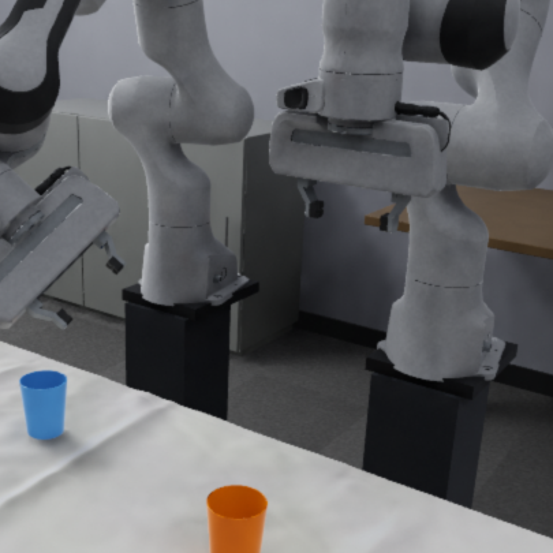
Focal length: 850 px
Where along the depth axis is the blue cup @ (44, 395), counting from the camera? (in metres) Use a full sentence.
The blue cup @ (44, 395) lies at roughly 1.10 m from the camera.
I need the actual distance from point (8, 227) to the blue cup @ (44, 395), not the on-screen one. (in metres) Use a full sentence.
The blue cup @ (44, 395) lies at a distance from point (8, 227) of about 0.27 m.
Distance of point (272, 425) from the lens? (in metres) Use a full sentence.
Relative to the camera, point (272, 425) sits at a depth of 2.74 m.
